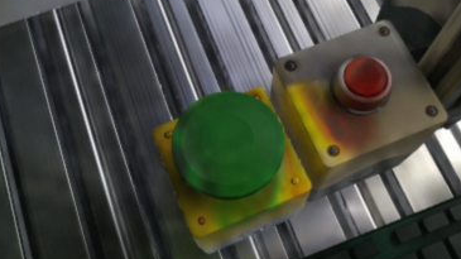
What's the depth of the button box near (355, 106) in this frame?
[a] 23 cm
[b] 12 cm
Answer:
a
What distance separates the yellow button box near (248, 166) from the camera?
[a] 40 cm
[b] 21 cm
Answer:
b
What's the actual width across the yellow button box near (248, 166)?
[a] 7 cm
[b] 13 cm
Answer:
a
